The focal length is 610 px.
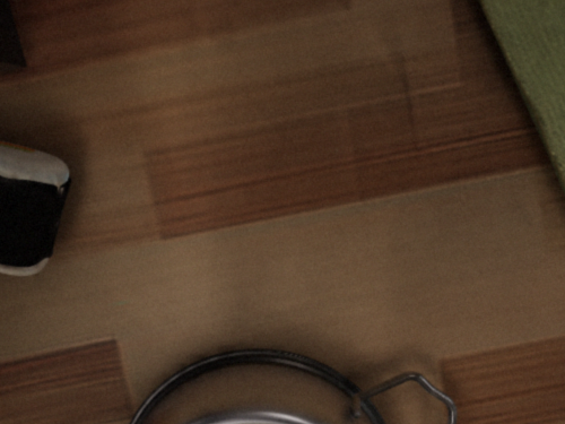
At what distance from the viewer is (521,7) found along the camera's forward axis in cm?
18.3

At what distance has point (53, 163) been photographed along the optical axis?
179 millimetres

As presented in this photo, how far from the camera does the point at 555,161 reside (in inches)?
7.55

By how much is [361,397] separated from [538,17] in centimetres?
13.1

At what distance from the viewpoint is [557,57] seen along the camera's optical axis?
0.610 feet

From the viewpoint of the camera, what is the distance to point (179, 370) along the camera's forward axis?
0.676 feet

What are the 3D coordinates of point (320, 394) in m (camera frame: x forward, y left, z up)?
(0.192, -0.012, -0.058)

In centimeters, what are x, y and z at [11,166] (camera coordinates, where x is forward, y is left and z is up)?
(16.9, 7.5, 1.3)

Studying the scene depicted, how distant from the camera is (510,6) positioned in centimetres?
18.3

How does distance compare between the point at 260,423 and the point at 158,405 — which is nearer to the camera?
the point at 260,423

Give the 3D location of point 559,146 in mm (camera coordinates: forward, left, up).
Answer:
(191, -87, 21)

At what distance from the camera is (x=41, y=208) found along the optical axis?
0.576 feet

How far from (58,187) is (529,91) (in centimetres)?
14.6

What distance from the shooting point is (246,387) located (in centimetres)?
18.7

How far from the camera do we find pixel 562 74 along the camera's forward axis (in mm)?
187

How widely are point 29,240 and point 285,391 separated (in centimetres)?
8.8

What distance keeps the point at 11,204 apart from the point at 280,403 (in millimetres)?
96

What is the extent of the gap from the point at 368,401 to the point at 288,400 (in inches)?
1.52

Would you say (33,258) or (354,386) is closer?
(33,258)

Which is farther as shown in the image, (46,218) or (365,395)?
(365,395)
